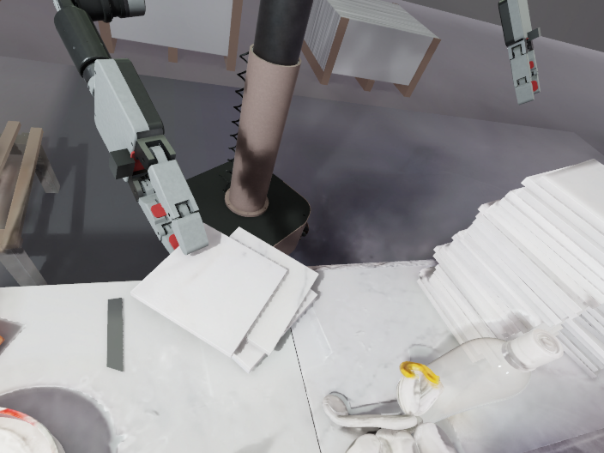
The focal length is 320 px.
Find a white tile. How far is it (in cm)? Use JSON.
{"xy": [214, 287], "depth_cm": 42.7}
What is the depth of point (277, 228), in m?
1.330
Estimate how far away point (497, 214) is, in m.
0.397
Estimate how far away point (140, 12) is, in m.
0.515
